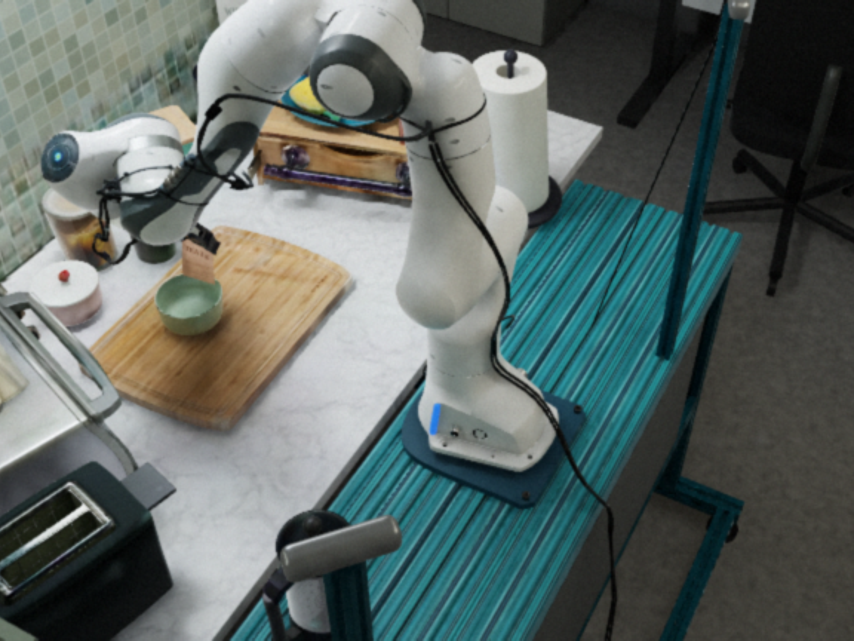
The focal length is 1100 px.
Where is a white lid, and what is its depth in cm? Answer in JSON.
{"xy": [54, 278], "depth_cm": 189.5}
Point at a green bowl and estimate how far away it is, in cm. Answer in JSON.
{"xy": [175, 298], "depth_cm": 190.6}
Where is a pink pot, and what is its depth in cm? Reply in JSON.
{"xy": [79, 316], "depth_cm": 188.4}
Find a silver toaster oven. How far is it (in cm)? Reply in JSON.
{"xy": [18, 457], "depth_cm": 144.7}
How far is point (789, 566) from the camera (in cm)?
261.1
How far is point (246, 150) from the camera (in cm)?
140.8
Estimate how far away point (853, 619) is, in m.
2.52
